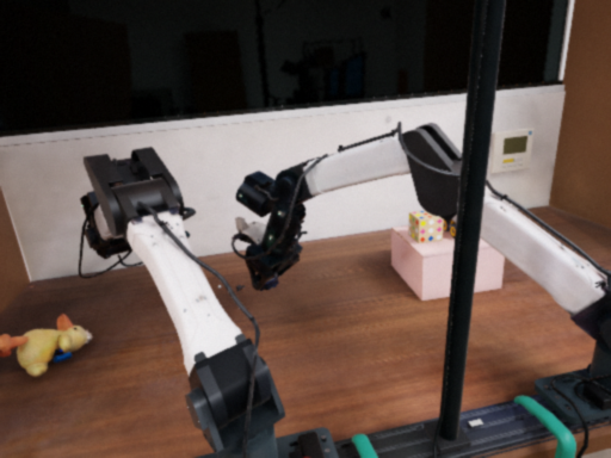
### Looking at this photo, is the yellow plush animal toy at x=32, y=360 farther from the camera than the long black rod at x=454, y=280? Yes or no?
Yes

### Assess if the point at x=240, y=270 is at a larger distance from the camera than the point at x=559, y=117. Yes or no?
No

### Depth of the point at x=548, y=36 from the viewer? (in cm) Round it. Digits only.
122

